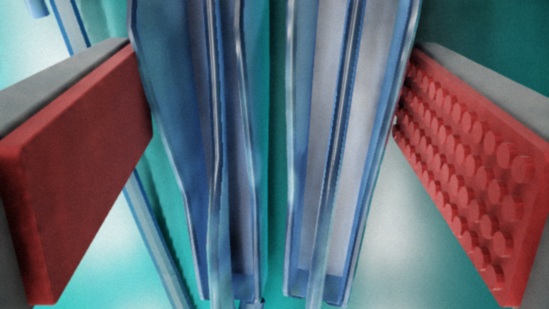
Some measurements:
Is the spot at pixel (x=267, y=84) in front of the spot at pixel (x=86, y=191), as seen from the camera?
No.
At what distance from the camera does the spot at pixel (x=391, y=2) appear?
0.106 m.
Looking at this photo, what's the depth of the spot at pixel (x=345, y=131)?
0.106 m.
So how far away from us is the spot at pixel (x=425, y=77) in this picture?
0.085 m.
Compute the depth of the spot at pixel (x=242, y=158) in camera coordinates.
0.125 m.
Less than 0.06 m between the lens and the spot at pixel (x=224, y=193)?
No.
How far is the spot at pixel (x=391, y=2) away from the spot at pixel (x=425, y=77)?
0.029 m.
